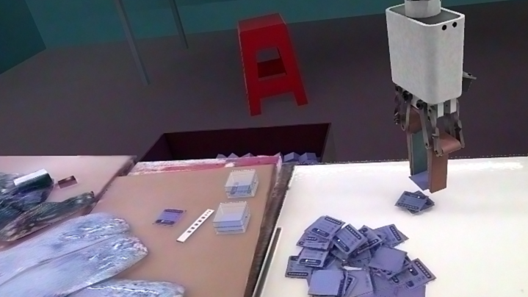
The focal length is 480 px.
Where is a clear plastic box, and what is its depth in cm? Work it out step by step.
Pixel: (224, 215)
Endpoints: (212, 219), (250, 216)
Apparent size = sqrt((250 - 212)^2 + (219 - 216)^2) = 38 px
Real size: about 4.6 cm
Depth = focal length * real size / apparent size = 480 * 4.6 / 38 = 58.1 cm
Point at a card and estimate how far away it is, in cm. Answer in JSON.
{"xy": [327, 226], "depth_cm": 55.0}
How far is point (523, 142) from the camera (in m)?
2.027
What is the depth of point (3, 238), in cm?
61.2
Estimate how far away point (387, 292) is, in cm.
47.5
